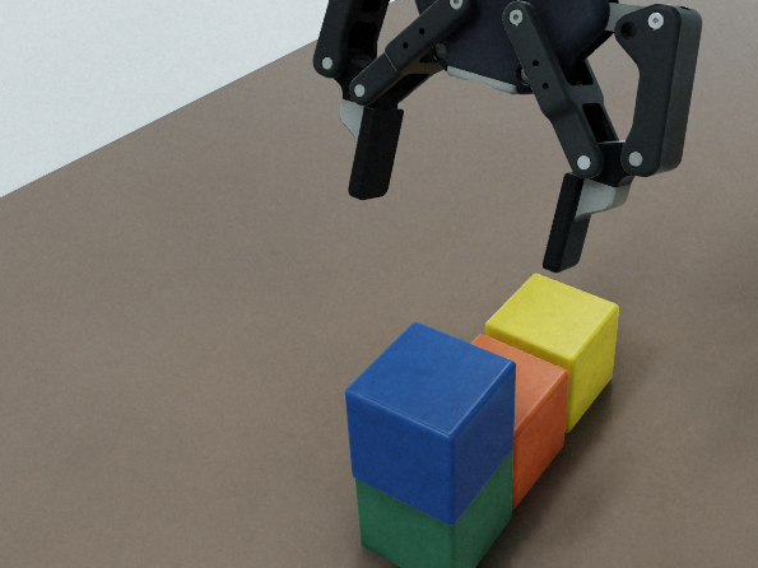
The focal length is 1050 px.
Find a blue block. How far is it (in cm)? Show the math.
Location: (429, 460)
Endpoints: (390, 496), (467, 341)
Size in the image = √((467 − 390)² + (496 − 341)²) = 173 px
True size ≈ 6.9 cm
Distance = focal length × true size / size in the image = 1050 × 6.9 / 173 = 41.9 cm
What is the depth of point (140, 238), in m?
0.659
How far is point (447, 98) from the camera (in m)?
0.811
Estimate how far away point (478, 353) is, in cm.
42.1
